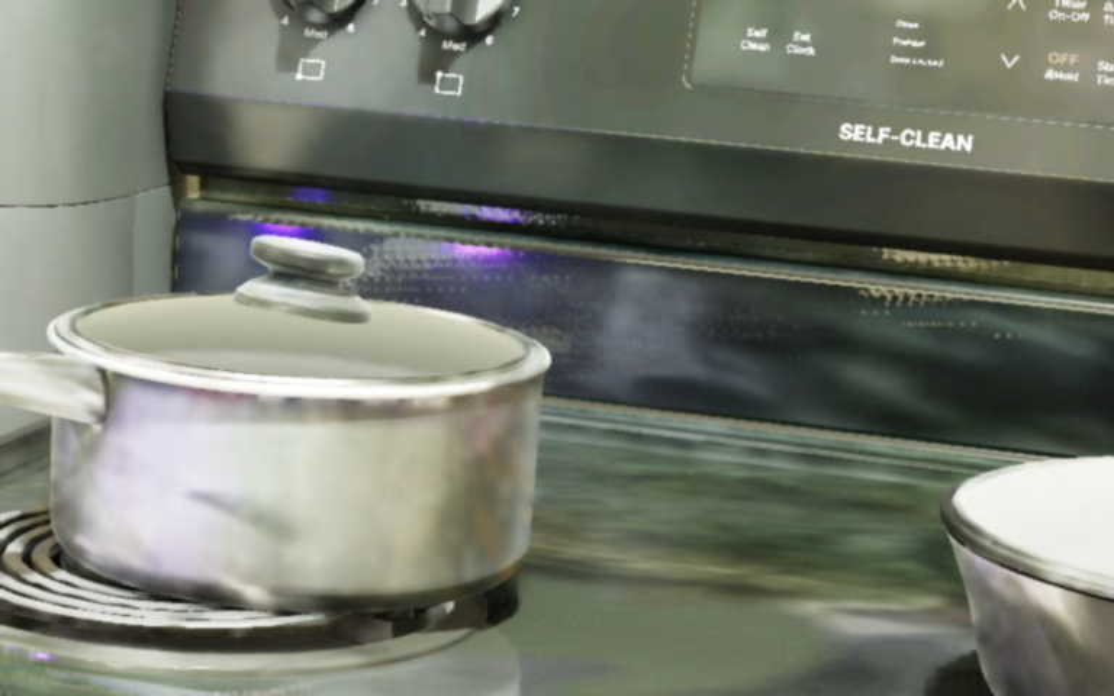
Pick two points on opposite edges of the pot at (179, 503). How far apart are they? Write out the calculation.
Actual size: about 18.4 cm
Opposite edges: (51, 454), (533, 485)
Size in the image = sqrt((533 - 51)^2 + (485 - 454)^2) = 483 px
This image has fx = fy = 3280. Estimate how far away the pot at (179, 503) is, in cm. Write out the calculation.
Depth = focal length * actual size / size in the image = 3280 * 18.4 / 483 = 125.0 cm
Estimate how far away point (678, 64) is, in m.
1.60
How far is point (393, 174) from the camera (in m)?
1.65
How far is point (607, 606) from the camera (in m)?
1.31
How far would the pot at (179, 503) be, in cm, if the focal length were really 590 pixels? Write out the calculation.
Depth = focal length * actual size / size in the image = 590 * 18.4 / 483 = 22.5 cm
